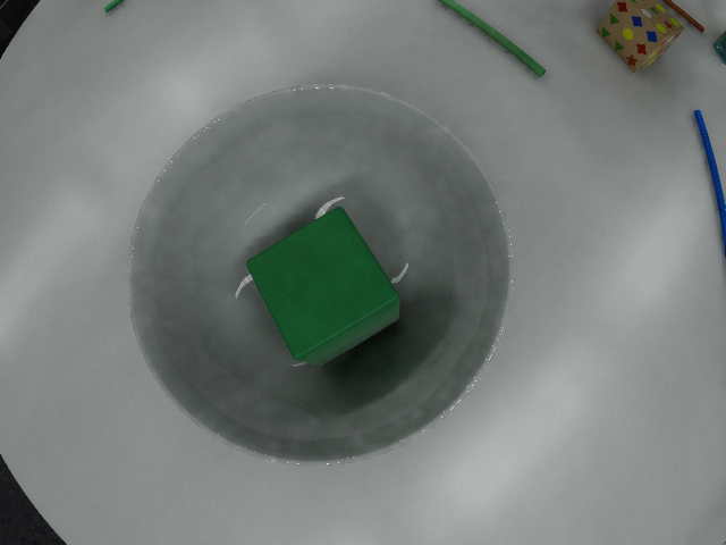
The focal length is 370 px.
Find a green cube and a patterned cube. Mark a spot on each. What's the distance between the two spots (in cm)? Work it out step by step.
Green cube: pixel (304, 276), depth ~ 15.1 cm
Patterned cube: pixel (630, 24), depth ~ 21.0 cm
Offset across the image ~ 33.0 cm
Depth offset = 21.0 - 15.1 = 5.9 cm
Total distance = sqrt(offset across the image**2 + depth offset**2) = sqrt(33.0**2 + 5.9**2) = 33.5 cm
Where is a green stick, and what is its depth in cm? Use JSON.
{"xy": [518, 56], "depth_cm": 23.6}
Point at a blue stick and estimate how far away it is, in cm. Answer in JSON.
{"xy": [709, 156], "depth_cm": 21.8}
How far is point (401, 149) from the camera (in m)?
0.165
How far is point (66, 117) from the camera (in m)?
0.249
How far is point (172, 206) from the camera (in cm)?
15.1
